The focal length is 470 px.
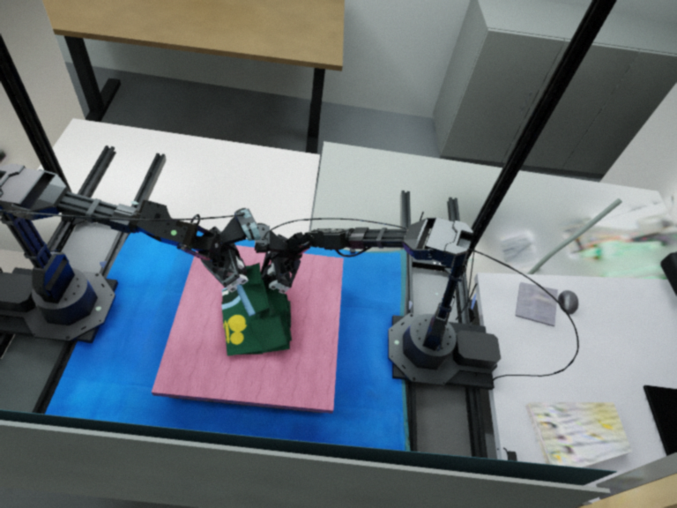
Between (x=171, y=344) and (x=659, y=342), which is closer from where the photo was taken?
(x=171, y=344)

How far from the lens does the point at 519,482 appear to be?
66.7cm

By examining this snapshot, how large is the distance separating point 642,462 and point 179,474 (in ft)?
3.652

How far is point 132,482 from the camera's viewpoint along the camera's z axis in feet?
2.844

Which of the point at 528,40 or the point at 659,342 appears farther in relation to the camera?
the point at 528,40

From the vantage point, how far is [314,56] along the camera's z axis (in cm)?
217.9

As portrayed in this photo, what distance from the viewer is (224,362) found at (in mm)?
1113

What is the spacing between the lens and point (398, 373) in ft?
4.013

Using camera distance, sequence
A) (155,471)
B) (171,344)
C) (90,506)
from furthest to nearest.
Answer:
(90,506), (171,344), (155,471)

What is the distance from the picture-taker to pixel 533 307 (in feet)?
4.659

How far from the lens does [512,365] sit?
4.263 ft

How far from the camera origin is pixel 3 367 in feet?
3.746

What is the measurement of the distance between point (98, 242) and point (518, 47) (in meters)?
2.149

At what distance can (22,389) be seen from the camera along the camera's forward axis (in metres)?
1.116

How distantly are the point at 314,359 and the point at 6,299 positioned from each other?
767 millimetres

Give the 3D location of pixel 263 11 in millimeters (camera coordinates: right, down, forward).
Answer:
(-382, -1231, 2376)

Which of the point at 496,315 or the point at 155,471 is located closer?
the point at 155,471

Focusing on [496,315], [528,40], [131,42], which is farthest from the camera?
[528,40]

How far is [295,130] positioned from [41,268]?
6.961 feet

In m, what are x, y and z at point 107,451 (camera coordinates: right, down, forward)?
(-0.345, 0.296, 0.701)

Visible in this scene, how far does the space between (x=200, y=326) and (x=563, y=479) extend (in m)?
0.833

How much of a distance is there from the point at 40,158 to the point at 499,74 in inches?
85.83

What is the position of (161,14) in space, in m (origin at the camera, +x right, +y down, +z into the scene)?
(-0.842, -1.140, 2.233)
